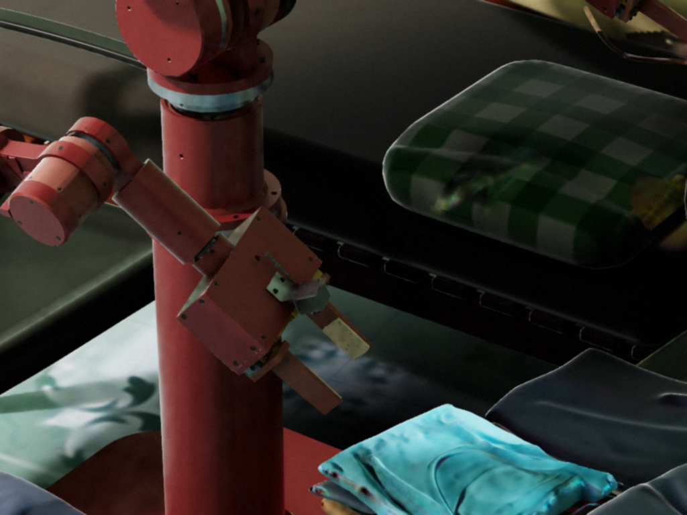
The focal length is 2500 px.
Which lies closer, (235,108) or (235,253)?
(235,253)

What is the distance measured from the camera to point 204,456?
2.62 m

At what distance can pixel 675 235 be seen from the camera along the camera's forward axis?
3.00 metres

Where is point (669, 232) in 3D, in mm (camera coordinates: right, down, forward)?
(392, -30, 3011)

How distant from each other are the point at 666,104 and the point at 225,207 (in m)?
0.86

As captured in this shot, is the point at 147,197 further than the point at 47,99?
No

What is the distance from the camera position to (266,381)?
2.59m

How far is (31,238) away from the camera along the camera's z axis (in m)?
3.07

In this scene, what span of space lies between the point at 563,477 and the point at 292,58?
4.105 feet

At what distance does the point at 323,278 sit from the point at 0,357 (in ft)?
2.45

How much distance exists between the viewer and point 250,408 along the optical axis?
2593 millimetres

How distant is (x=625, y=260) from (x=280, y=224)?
0.84 m

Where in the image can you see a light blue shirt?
[443,459]

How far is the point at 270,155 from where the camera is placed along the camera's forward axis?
10.599 feet

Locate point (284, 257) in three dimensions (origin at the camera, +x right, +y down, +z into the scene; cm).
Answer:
(-5.1, 0.0, 216.9)

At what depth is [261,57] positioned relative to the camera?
2.45 m

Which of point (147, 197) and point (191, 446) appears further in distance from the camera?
point (191, 446)

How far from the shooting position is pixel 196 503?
104.27 inches
